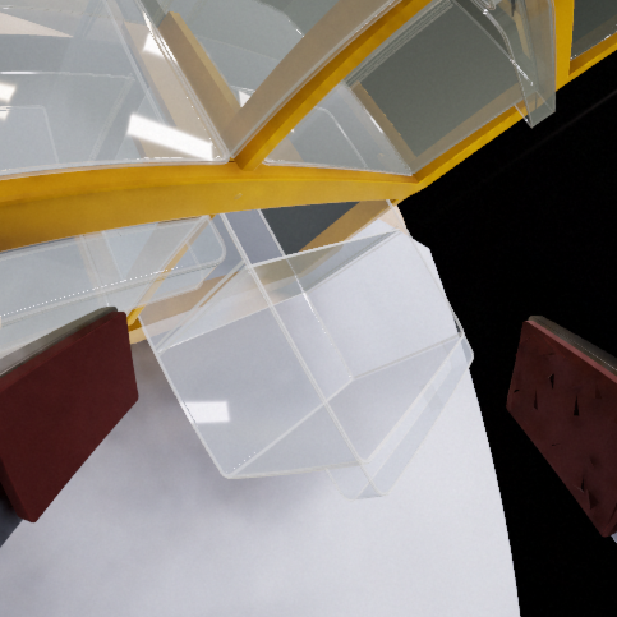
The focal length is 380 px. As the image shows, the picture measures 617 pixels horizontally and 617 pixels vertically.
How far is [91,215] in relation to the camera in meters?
0.06

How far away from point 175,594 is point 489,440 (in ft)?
3.92

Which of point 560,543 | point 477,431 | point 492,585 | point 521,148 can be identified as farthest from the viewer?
point 521,148

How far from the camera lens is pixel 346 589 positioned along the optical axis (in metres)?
0.18

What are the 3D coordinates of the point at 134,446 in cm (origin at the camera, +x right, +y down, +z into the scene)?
(-7.7, 6.1, 15.0)

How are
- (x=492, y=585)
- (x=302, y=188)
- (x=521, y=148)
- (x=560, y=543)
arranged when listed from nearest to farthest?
(x=302, y=188) → (x=492, y=585) → (x=560, y=543) → (x=521, y=148)

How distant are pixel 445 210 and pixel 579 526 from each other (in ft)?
3.83

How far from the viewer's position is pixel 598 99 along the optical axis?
0.86 metres

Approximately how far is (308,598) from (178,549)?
0.259ft

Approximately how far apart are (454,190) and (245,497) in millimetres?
1355

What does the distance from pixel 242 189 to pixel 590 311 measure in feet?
3.83

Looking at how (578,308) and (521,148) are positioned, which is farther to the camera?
(521,148)

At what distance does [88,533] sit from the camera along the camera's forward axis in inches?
4.62

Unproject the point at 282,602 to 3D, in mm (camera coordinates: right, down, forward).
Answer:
(-14, 149, 154)

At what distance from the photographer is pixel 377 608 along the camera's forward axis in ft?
0.60

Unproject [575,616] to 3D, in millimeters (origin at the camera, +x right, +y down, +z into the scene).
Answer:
(832, 979, 706)

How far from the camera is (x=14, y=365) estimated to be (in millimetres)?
44

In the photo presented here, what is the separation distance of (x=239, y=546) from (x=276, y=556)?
0.02 metres

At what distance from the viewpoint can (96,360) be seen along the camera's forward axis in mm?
63

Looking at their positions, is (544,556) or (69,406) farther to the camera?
(544,556)

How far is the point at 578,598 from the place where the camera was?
0.72 meters

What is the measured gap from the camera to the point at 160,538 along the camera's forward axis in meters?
0.14

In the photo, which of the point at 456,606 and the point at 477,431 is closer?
the point at 456,606
